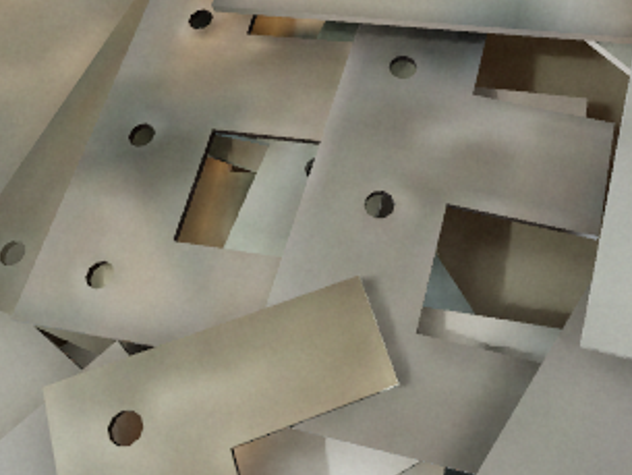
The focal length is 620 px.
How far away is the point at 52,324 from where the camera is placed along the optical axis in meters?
0.109

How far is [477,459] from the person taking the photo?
8.5 cm

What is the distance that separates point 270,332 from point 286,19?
7.2 cm

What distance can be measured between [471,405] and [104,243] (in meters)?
0.068

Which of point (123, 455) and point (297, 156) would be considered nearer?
point (123, 455)

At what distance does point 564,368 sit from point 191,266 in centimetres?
6.1

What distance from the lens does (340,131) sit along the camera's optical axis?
0.108 meters

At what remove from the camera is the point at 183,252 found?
0.109 metres

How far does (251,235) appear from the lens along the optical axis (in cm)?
10.9

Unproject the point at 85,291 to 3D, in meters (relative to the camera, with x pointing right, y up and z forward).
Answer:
(-0.038, -0.009, 0.110)

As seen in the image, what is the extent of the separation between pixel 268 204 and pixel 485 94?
0.045 meters

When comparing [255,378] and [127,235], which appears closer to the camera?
[255,378]

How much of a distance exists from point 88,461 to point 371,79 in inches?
2.96

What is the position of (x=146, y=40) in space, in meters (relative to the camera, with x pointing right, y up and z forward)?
(-0.033, 0.039, 0.130)

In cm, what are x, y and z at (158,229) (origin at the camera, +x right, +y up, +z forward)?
(-2.7, 0.1, 11.2)

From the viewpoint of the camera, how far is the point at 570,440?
0.077m

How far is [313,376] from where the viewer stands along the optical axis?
0.298ft

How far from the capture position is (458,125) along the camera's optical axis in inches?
4.17

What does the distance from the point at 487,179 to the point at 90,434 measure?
2.81 inches

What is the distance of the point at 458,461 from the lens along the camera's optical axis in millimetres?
85

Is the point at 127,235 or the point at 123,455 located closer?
the point at 123,455
